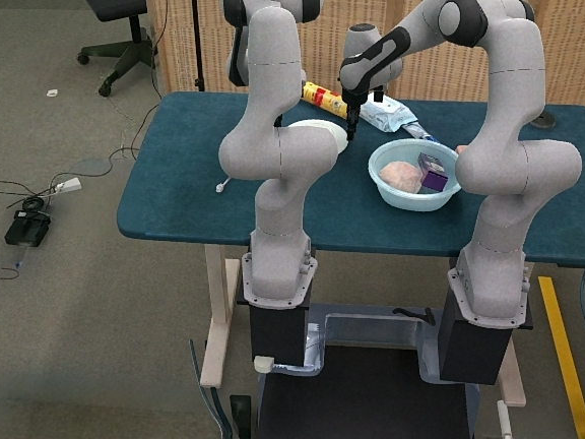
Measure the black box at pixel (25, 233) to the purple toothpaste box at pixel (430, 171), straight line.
roughly 1.81 metres
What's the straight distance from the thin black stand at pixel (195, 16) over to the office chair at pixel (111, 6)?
roughly 0.99 metres
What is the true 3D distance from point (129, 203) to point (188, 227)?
roughly 0.20 metres
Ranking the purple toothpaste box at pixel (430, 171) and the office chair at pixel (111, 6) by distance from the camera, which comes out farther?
the office chair
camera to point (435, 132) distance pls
roughly 2.17 metres
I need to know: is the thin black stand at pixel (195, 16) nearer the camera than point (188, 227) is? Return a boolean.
false
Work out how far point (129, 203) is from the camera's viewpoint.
roughly 1.91 metres
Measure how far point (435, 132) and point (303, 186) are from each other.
roughly 0.80 metres
